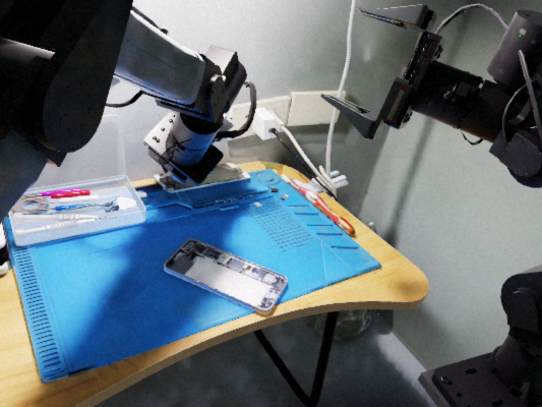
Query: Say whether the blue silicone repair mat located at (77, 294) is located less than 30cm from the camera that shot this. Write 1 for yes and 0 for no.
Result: 0
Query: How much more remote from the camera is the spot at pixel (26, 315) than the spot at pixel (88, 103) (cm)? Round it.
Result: about 19cm
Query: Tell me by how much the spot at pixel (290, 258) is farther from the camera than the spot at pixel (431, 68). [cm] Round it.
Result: about 17cm
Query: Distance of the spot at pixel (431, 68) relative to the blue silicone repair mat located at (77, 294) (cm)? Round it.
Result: about 47cm
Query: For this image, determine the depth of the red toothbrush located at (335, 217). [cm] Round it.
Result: about 77cm
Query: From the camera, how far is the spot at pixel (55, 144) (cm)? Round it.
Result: about 31cm
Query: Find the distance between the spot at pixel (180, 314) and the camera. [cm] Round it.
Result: about 57cm
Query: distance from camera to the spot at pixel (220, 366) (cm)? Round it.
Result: about 103cm
